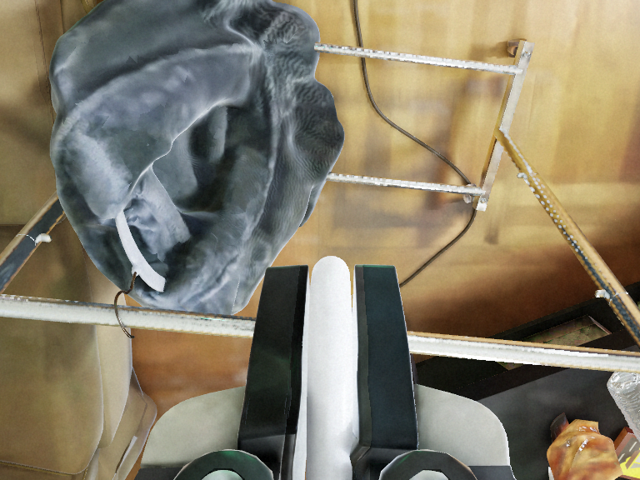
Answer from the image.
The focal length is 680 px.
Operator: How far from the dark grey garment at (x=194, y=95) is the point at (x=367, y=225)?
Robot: ~2.5 ft
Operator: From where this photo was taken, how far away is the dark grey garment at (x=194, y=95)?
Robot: ~2.8 ft
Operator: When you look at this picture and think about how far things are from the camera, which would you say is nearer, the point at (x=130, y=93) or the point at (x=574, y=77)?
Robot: the point at (x=130, y=93)
